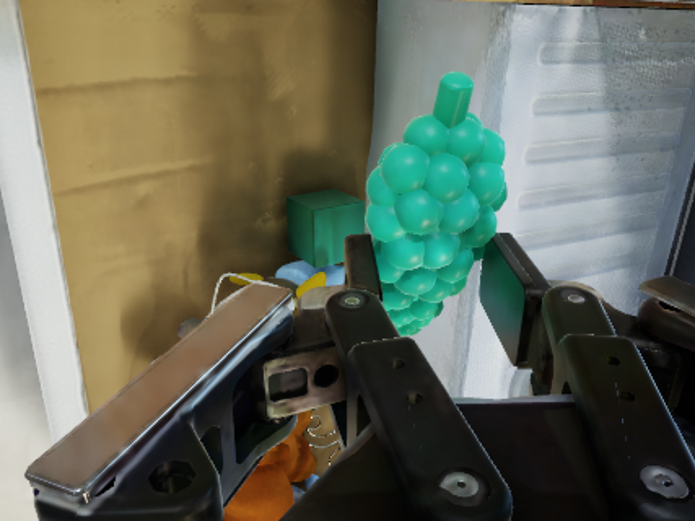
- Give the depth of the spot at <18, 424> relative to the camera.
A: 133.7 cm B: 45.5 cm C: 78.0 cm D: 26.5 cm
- C
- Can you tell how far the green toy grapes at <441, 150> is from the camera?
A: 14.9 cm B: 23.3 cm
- A
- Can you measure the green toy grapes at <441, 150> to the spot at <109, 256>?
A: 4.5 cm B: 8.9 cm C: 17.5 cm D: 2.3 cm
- C
